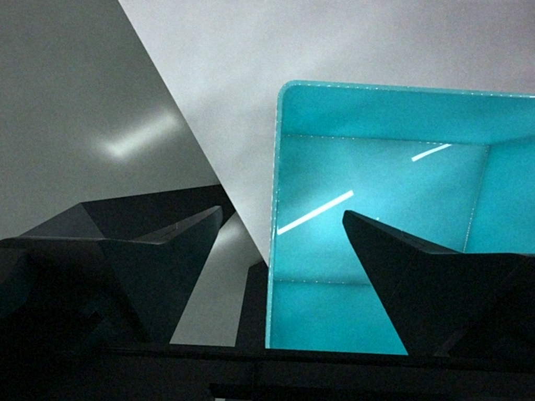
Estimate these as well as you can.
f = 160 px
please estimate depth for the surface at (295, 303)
19.6 centimeters.
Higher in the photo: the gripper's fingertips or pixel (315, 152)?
Pixel (315, 152).
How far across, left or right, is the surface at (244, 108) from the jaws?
Left by 4.4 centimeters.
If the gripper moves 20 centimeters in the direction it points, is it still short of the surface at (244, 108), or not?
No.
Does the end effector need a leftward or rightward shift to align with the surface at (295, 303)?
Right.
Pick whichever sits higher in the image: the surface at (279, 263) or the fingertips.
The fingertips.
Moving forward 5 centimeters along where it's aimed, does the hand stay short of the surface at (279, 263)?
Yes.
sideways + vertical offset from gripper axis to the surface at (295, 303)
Right by 2.4 centimeters / down by 14.2 centimeters.
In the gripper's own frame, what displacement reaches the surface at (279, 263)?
Right by 0.4 centimeters / down by 12.3 centimeters / forward by 7.0 centimeters.
